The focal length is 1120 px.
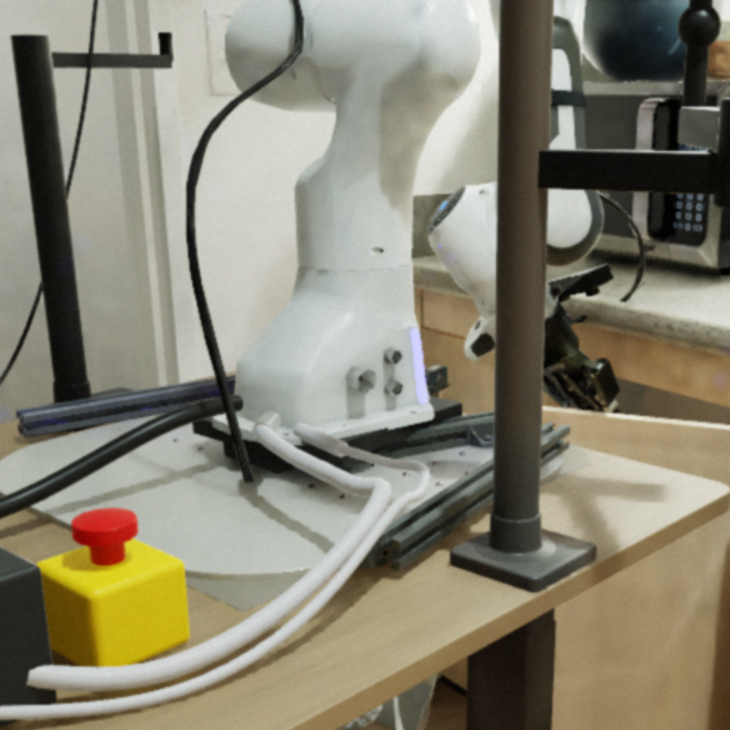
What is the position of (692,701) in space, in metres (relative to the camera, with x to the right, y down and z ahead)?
(0.429, 0.439, 1.406)

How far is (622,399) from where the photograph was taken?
87.82 inches

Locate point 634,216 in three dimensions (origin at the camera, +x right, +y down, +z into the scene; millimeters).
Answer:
(405, -220, 1683)

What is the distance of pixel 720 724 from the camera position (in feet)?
4.578

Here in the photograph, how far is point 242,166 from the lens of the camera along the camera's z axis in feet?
5.679

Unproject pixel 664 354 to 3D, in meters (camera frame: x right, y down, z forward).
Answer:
(0.397, -0.013, 1.469)

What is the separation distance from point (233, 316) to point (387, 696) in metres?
1.146

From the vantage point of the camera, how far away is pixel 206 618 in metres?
0.756

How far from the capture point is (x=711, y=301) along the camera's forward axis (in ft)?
4.921

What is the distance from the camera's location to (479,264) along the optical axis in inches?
52.11

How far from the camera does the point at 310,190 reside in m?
1.042

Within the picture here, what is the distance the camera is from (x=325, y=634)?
0.729 m

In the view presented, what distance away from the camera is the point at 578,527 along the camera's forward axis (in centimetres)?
90.0
